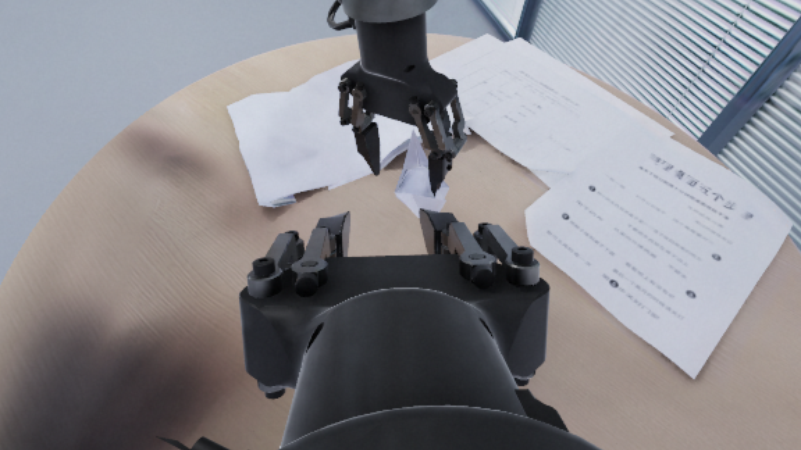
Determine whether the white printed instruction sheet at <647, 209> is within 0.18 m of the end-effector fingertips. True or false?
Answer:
false
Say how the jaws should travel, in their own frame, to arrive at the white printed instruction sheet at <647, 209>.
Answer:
right: 0.313 m, down: 0.059 m and forward: 0.215 m
